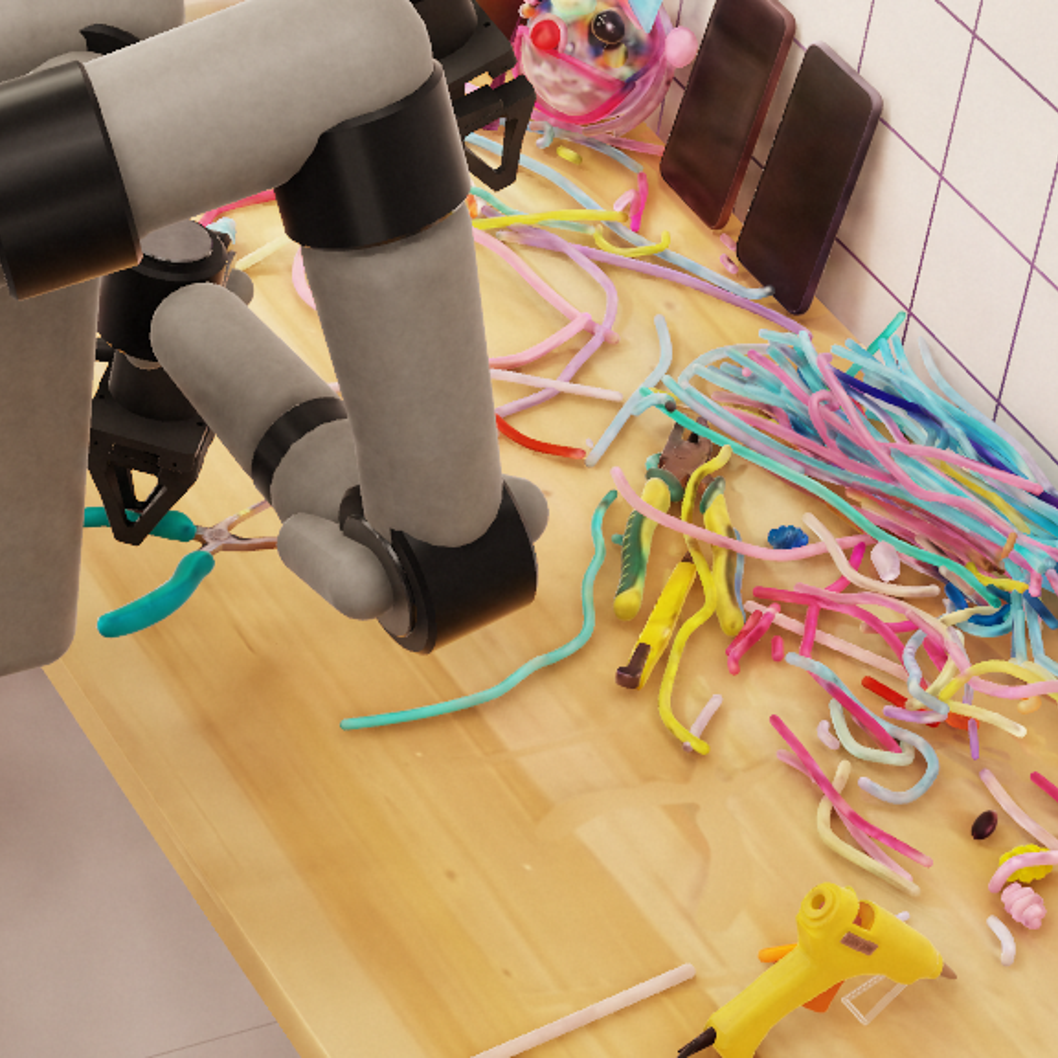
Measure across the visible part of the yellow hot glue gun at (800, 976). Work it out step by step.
Physical size ~ 11.8 cm
Endpoints: (703, 1027), (905, 922)
Size in pixels = sqrt((905 - 703)**2 + (1027 - 922)**2) = 228 px
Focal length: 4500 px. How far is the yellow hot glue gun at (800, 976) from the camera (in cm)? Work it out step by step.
Distance = focal length * physical size / size in pixels = 4500 * 11.8 / 228 = 232.9 cm
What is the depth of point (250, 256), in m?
2.85
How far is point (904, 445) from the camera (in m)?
2.65
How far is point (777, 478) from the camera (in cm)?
271.9
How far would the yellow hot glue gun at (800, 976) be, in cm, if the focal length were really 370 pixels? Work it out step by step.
Distance = focal length * physical size / size in pixels = 370 * 11.8 / 228 = 19.1 cm
